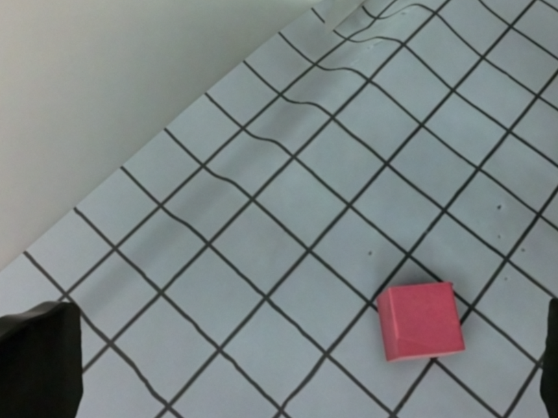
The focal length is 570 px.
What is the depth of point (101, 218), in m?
0.371
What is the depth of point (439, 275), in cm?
35.1
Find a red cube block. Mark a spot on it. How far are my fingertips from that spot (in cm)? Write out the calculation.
Where the fingertips would meet: pixel (310, 343), depth: about 11.5 cm
Red cube block: pixel (419, 329), depth: about 30.2 cm
Forward = object depth - fingertip depth = 30.2 - 11.5 = 18.7 cm
Right of the fingertips: about 6.5 cm
Down from the fingertips: about 5.5 cm
Total distance = sqrt(forward^2 + right^2 + down^2) = sqrt(18.7^2 + 6.5^2 + 5.5^2) = 20.5 cm
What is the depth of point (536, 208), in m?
0.373
